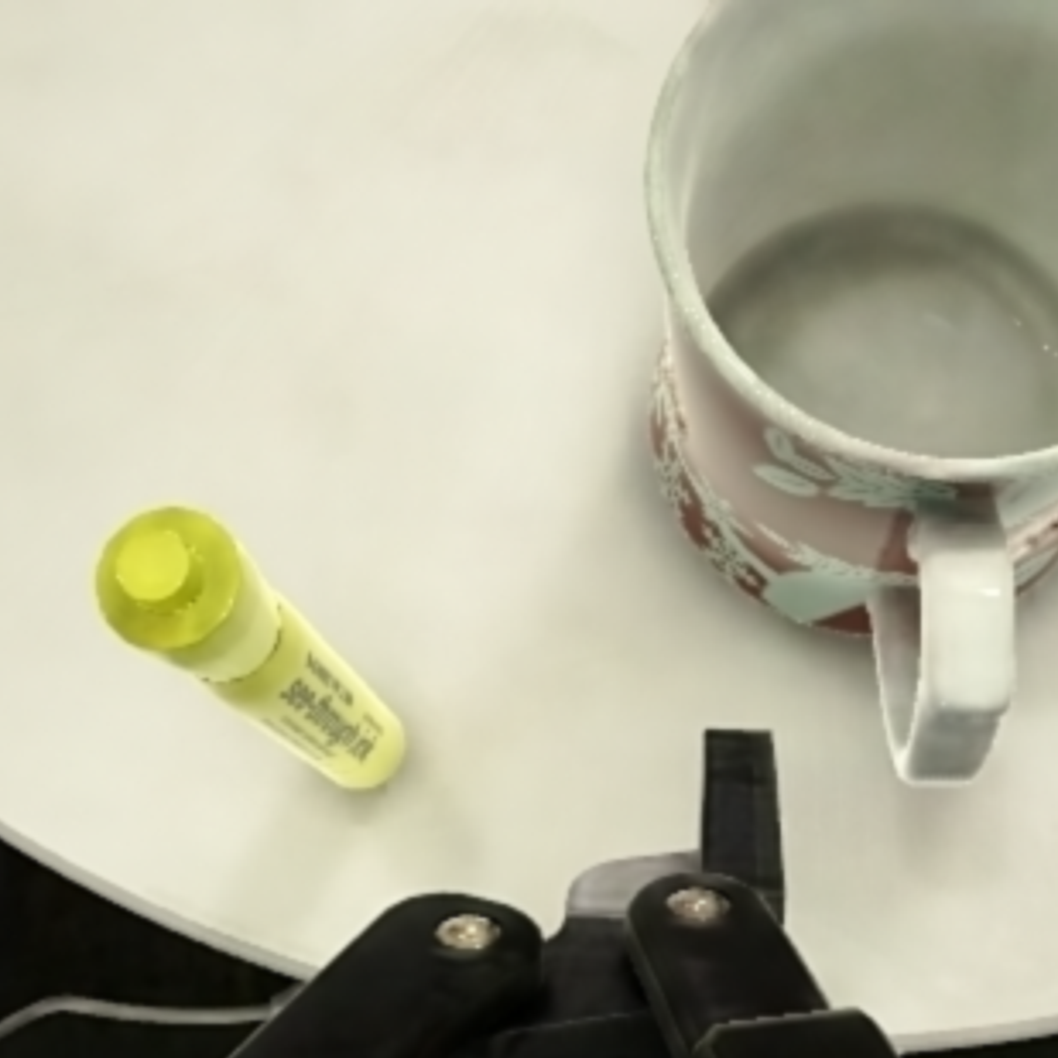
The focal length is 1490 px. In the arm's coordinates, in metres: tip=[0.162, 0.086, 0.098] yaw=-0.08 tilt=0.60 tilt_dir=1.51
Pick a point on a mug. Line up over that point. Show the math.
Mug: pixel (956, 279)
Spot straight below the gripper: (834, 895)
Error right in the picture ≈ 0.022 m
Error up in the picture ≈ 0.125 m
Picture right, in the arm's axes = (cos(yaw), sin(yaw)) = (cos(-0.08), sin(-0.08)) = (0.997, -0.080)
Picture up, in the arm's axes = (-sin(yaw), cos(yaw)) = (0.080, 0.997)
Move = error right * picture right + error up * picture up = 0.022 * (0.997, -0.080) + 0.125 * (0.080, 0.997) = (0.032, 0.123) m
New position = tip + move = (0.162, 0.086) + (0.032, 0.123) = (0.194, 0.209) m
Length of the move = sqrt(0.032^2 + 0.123^2) = 0.127 m
Lined up already (within 0.02 m)? 0.127 >= 0.02, so no
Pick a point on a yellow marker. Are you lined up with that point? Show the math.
Yellow marker: pixel (326, 724)
Spot straight below the gripper: (834, 895)
Error right in the picture ≈ -0.087 m
Error up in the picture ≈ 0.019 m
Picture right, in the arm's axes = (cos(yaw), sin(yaw)) = (cos(-0.08), sin(-0.08)) = (0.997, -0.080)
Picture up, in the arm's axes = (-sin(yaw), cos(yaw)) = (0.080, 0.997)
Move = error right * picture right + error up * picture up = -0.087 * (0.997, -0.080) + 0.019 * (0.080, 0.997) = (-0.085, 0.026) m
New position = tip + move = (0.162, 0.086) + (-0.085, 0.026) = (0.077, 0.112) m
Length of the move = sqrt((-0.085)^2 + 0.026^2) = 0.089 m
Lined up (within 0.02 m)? 0.089 >= 0.02, so no
